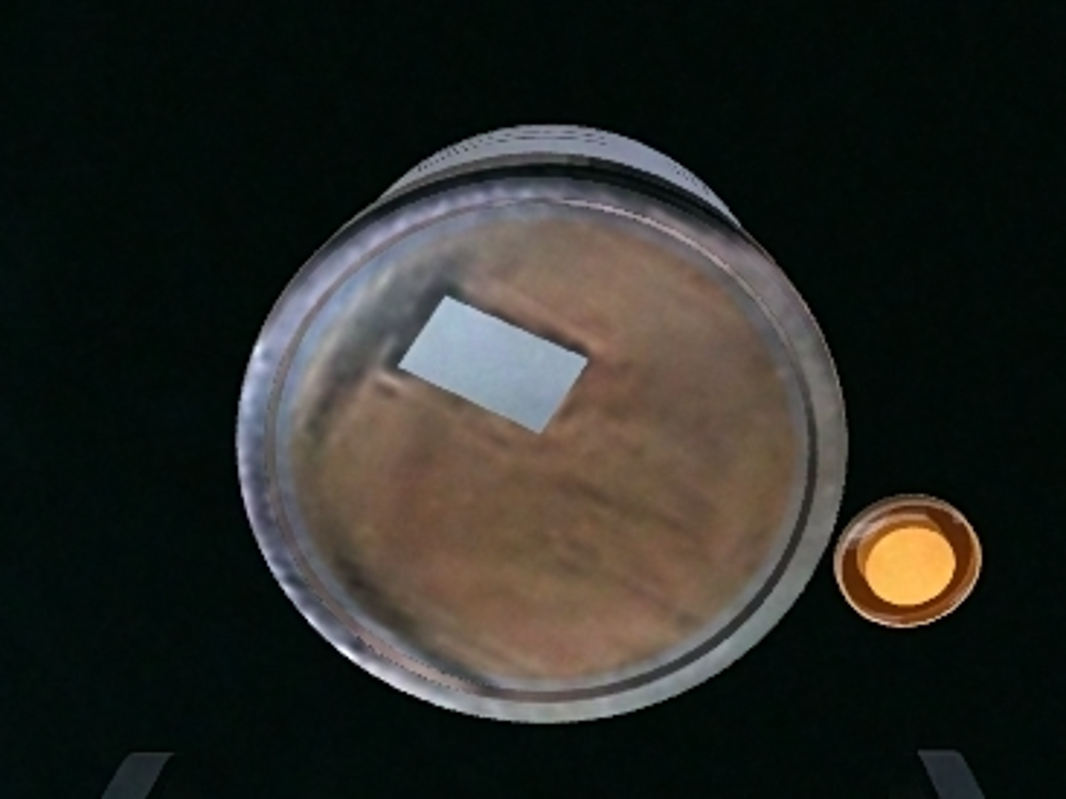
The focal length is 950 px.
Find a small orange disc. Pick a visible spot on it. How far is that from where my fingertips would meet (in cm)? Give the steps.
Where the fingertips would meet: at (547, 771), depth: about 12.4 cm
Small orange disc: at (887, 547), depth: about 19.4 cm
Forward = object depth - fingertip depth = 19.4 - 12.4 = 7.0 cm
Right of the fingertips: about 6.7 cm
Down from the fingertips: about -1.0 cm
Total distance = sqrt(forward^2 + right^2 + down^2) = sqrt(7.0^2 + 6.7^2 + (-1.0)^2) = 9.7 cm
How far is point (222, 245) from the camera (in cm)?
18.4
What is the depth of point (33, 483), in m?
0.197
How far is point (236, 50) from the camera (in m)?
0.174
